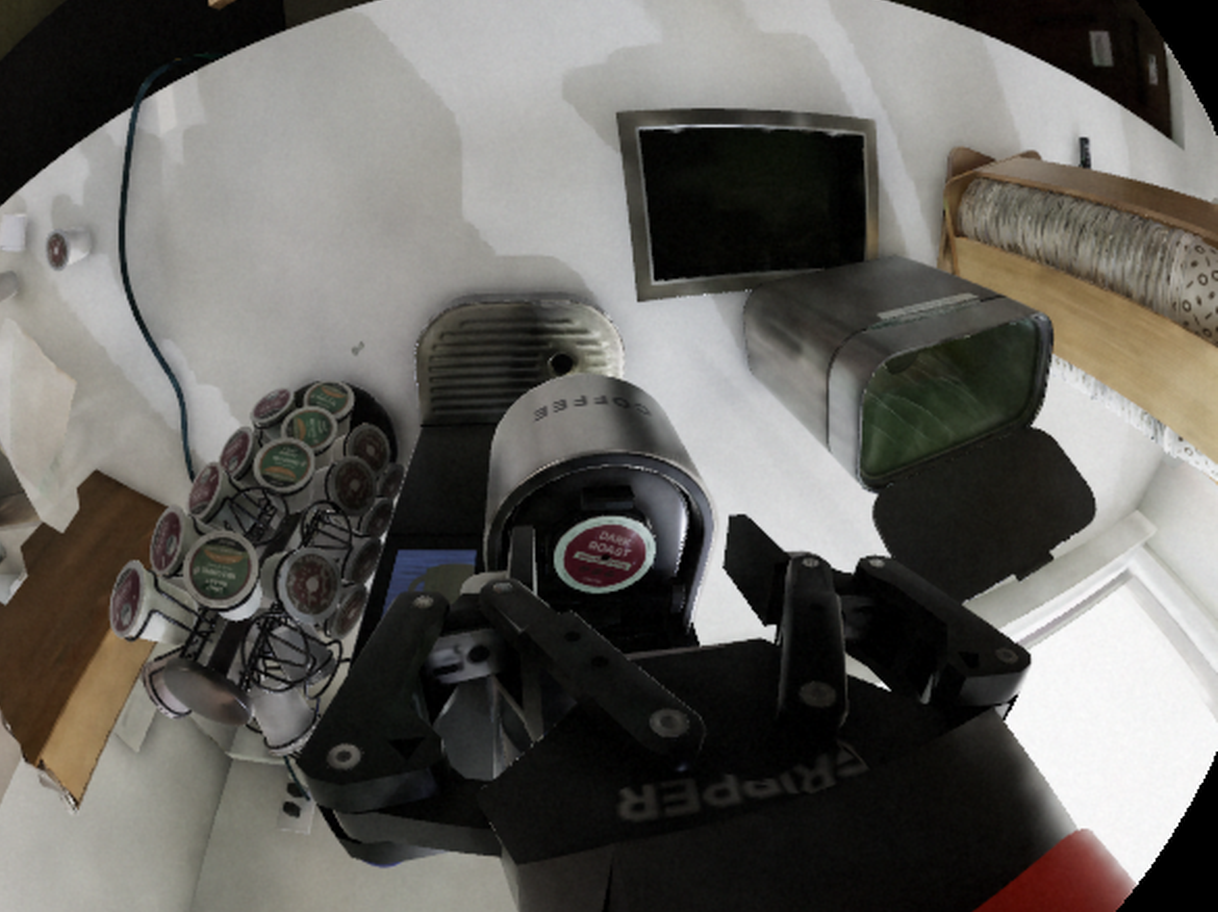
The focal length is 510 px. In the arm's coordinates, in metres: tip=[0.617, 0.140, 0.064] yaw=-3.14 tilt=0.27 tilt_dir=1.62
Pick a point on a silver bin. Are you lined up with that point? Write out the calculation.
Silver bin: at (973, 519)
Where the gripper would land: (604, 454)
Gap right in the picture ≈ 0.306 m
Gap up in the picture ≈ -0.087 m
Picture right, in the arm's axes = (cos(yaw), sin(yaw)) = (cos(-3.14), sin(-3.14)) = (-1.000, -0.002)
Picture up, in the arm's axes = (-sin(yaw), cos(yaw)) = (0.002, -1.000)
Move = gap right × picture right + gap up × picture up = 0.306 × (-1.000, -0.002) + (-0.087) × (0.002, -1.000) = (-0.306, 0.086) m
New position = tip + move = (0.617, 0.140) + (-0.306, 0.086) = (0.311, 0.226) m
Distance to move = √((-0.306)² + 0.086²) = 0.318 m
Lined up (within 0.02 m)? 0.318 ≥ 0.02, so no
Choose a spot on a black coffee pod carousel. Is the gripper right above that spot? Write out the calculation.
Black coffee pod carousel: at (205, 681)
Where the gripper would land: (604, 454)
Gap right in the picture ≈ -0.232 m
Gap up in the picture ≈ -0.120 m
Picture right, in the arm's axes = (cos(yaw), sin(yaw)) = (cos(-3.14), sin(-3.14)) = (-1.000, -0.002)
Picture up, in the arm's axes = (-sin(yaw), cos(yaw)) = (0.002, -1.000)
Move = gap right × picture right + gap up × picture up = -0.232 × (-1.000, -0.002) + (-0.120) × (0.002, -1.000) = (0.232, 0.120) m
New position = tip + move = (0.617, 0.140) + (0.232, 0.120) = (0.849, 0.260) m
Distance to move = √(0.232² + 0.120²) = 0.261 m
Lined up (within 0.02 m)? 0.261 ≥ 0.02, so no
